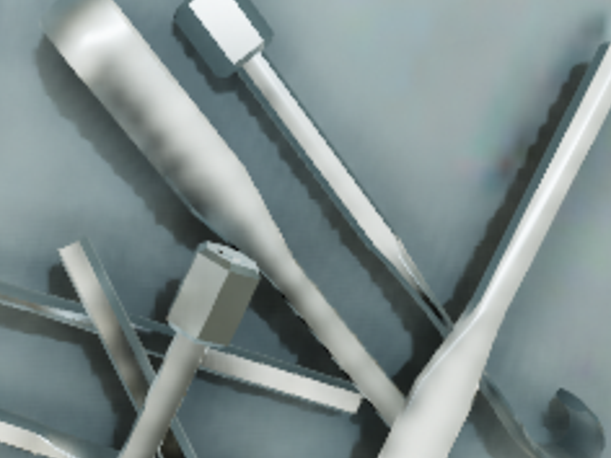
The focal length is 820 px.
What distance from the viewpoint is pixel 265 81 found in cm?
12.8

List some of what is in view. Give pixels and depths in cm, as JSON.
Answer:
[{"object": "loose bolt", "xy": [211, 14], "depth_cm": 12.3}]

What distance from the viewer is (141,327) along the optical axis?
5.05 inches

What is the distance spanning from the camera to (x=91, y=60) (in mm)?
116

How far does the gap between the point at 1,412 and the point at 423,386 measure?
0.069 metres

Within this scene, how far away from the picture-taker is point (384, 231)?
0.135 meters

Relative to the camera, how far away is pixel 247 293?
11.7cm

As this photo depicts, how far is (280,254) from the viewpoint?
0.418 feet

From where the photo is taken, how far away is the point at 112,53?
0.116 meters

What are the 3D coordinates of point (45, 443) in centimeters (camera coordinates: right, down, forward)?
(-4.4, 3.6, 13.0)

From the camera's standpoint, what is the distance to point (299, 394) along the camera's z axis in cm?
13.7

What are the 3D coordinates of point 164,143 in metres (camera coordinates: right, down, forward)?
(-0.022, -0.013, 0.121)
